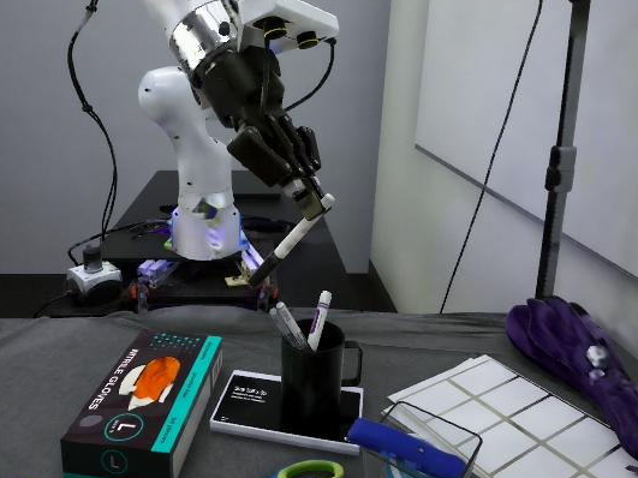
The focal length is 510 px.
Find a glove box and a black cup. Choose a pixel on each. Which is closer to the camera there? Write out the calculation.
Glove box: at (139, 436), depth ≈ 58.2 cm
Black cup: at (304, 388), depth ≈ 64.9 cm
Depths: 58.2 < 64.9
Closer to the camera: glove box
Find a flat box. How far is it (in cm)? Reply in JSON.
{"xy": [255, 418], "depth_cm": 67.0}
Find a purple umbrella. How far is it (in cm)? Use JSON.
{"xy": [554, 334], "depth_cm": 77.3}
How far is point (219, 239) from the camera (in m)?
1.064
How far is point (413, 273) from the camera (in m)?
2.019
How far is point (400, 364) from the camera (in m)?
0.815
